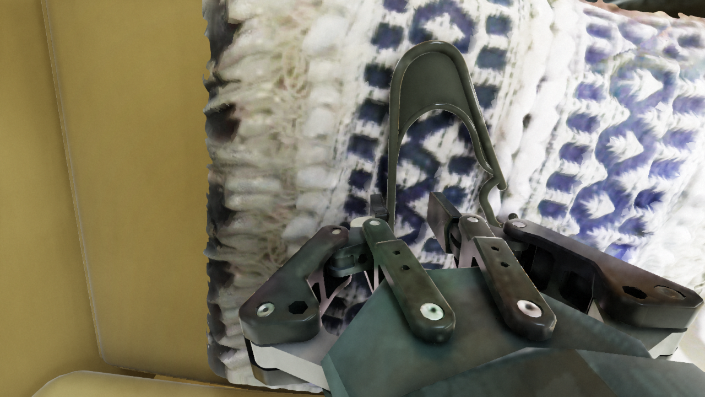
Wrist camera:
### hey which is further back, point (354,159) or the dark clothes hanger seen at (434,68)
point (354,159)

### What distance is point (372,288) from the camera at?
115 mm

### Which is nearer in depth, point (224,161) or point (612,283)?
point (612,283)

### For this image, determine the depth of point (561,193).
187 mm

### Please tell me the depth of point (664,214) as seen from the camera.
193 mm

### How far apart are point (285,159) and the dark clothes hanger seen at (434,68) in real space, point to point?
110 mm

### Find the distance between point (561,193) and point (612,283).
129 mm

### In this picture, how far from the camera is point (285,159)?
182 mm

